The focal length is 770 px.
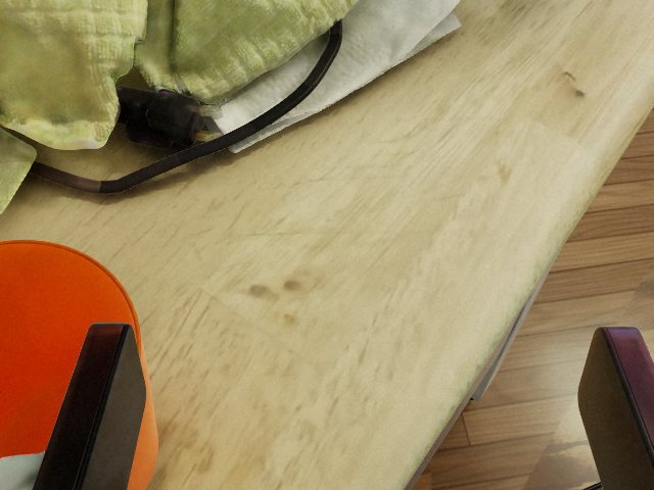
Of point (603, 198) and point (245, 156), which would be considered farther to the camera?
point (603, 198)

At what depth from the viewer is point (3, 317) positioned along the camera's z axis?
0.248m

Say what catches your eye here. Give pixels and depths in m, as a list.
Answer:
- black plug (142,117): 0.340 m

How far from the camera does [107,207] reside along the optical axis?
33.4 cm

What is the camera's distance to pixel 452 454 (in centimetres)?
120.5

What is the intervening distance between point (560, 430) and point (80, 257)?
1.141m

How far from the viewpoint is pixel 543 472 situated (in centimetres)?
119.5

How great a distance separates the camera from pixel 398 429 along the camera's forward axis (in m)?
0.285

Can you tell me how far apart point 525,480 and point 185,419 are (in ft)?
3.339

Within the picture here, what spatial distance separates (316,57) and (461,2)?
0.091 m

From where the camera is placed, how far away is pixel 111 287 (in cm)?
22.2

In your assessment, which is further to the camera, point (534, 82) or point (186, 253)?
point (534, 82)

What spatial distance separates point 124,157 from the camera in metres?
0.349

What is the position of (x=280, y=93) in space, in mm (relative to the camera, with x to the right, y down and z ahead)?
(-22, -71, 360)

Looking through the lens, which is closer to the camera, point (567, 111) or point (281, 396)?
point (281, 396)

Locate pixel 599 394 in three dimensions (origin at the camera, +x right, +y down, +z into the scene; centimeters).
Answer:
(4.8, 2.6, 13.5)

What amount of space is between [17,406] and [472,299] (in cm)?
17.9

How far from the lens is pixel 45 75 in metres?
0.316
